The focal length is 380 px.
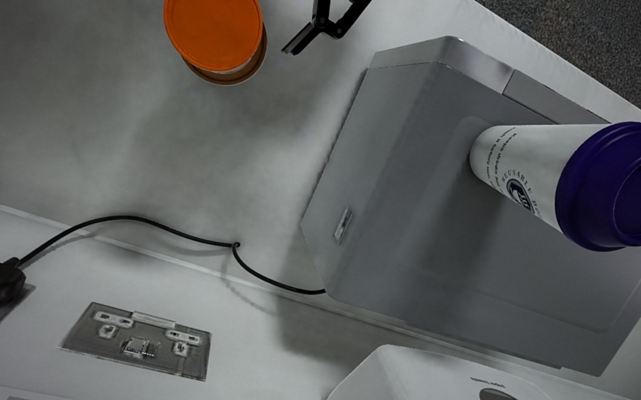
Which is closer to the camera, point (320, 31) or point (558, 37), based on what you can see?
point (320, 31)

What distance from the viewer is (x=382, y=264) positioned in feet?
1.355

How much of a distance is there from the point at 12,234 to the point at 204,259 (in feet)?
0.842

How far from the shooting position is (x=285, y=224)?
644 millimetres

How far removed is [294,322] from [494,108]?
0.426 m

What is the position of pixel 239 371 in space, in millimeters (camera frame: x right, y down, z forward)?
(-96, 203, 450)

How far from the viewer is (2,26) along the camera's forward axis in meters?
0.492

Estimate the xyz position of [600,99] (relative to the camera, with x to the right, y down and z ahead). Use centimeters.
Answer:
(51.3, -18.5, 69.6)

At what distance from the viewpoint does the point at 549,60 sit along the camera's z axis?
655 millimetres

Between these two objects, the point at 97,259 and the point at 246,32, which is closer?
the point at 246,32

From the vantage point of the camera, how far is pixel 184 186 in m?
0.594

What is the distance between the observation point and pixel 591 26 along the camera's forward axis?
1620 mm

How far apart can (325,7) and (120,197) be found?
1.383 ft

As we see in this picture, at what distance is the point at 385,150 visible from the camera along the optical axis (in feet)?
1.334

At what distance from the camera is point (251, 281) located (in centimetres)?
66.1

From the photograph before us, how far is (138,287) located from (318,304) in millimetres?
313

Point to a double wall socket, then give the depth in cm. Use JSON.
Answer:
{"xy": [166, 345], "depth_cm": 43.4}

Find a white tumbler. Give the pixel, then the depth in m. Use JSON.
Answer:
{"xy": [516, 152], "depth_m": 0.316}

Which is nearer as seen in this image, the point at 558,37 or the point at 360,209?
the point at 360,209
